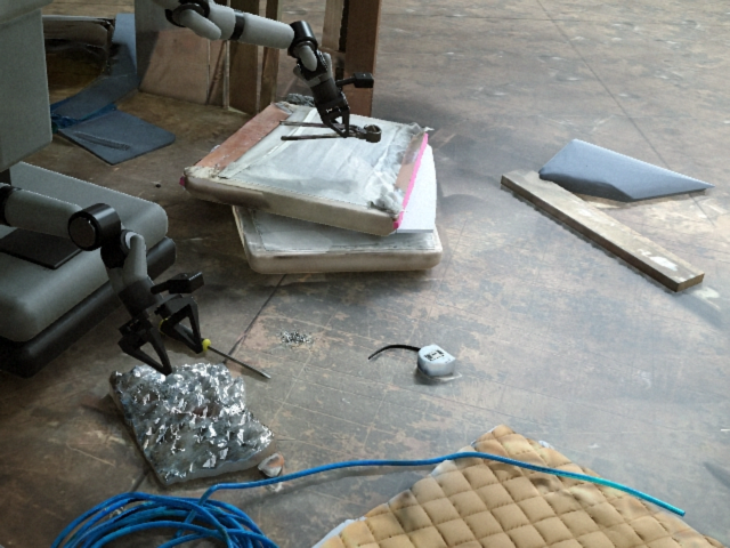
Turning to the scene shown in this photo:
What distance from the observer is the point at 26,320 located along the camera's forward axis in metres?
1.882

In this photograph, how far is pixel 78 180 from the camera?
2.267 meters

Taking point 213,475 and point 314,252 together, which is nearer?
point 213,475

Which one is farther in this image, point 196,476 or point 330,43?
point 330,43

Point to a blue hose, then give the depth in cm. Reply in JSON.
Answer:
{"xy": [82, 536], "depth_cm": 163.4}

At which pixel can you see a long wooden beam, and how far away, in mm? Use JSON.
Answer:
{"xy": [624, 249], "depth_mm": 2551}

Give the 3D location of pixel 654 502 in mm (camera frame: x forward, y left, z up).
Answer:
(1772, -475, -376)

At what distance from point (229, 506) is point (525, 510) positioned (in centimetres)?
49.2

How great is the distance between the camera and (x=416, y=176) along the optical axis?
8.523ft

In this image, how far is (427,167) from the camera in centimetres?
264.9

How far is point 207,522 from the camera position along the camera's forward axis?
1.723 meters

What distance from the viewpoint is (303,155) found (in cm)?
256.4

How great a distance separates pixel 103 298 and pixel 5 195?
419mm

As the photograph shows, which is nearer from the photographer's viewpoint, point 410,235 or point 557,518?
point 557,518

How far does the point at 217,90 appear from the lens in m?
3.108

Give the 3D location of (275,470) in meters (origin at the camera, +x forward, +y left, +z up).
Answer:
(1.832, 0.152, -0.334)

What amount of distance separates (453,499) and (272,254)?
0.753 metres

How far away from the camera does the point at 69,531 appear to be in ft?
5.469

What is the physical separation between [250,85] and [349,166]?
25.78 inches
